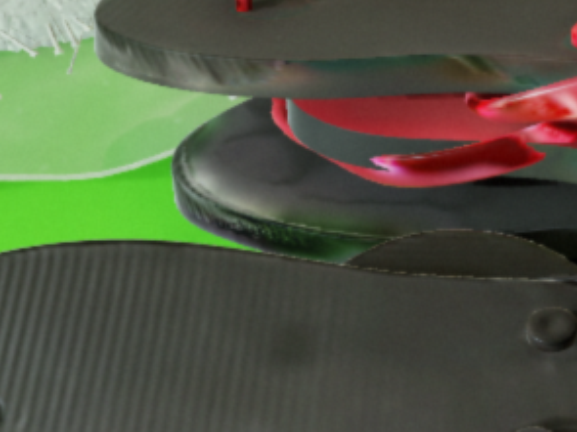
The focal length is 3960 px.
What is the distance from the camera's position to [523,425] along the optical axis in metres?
0.737

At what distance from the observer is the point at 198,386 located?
751 mm

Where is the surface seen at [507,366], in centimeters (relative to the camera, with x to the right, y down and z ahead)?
(4.1, 2.8, 74.8)

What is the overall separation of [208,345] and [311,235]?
9.7cm

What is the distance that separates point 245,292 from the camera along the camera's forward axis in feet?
2.523

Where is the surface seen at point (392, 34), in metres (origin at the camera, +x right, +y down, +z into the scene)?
(0.022, -0.039, 0.843)

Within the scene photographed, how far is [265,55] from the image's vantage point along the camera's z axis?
836 mm

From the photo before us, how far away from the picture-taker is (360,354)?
2.473 ft

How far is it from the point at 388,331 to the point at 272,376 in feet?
0.080

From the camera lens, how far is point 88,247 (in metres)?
0.783

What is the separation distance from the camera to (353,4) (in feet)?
2.822

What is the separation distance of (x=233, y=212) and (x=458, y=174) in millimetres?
54

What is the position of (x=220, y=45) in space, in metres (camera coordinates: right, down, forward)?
(-0.015, -0.036, 0.842)

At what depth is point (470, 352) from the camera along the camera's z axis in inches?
29.59

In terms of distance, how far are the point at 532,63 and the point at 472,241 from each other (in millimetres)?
40

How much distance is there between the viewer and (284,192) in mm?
865
